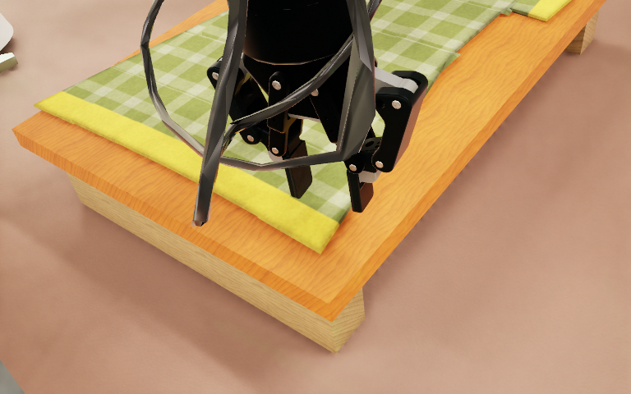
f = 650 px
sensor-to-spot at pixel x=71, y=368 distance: 514 mm
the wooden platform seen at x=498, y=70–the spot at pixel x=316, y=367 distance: 300 mm
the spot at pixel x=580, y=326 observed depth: 491 mm
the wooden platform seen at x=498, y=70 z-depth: 571 mm
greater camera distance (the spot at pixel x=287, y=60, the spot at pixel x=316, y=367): the spot at pixel x=316, y=367
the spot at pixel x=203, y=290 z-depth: 556 mm
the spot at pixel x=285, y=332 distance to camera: 516 mm
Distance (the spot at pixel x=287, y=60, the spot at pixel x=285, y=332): 253 mm
